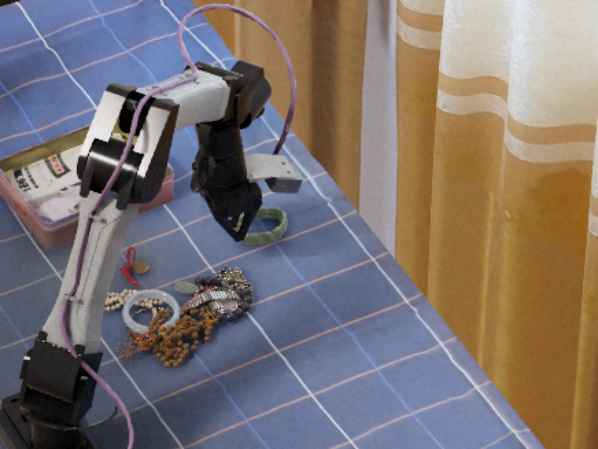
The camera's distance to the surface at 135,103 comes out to 3.72 m.
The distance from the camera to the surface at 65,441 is 3.78 m.
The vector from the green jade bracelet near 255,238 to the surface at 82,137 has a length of 0.31 m.
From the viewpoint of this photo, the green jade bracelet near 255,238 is 4.14 m away.
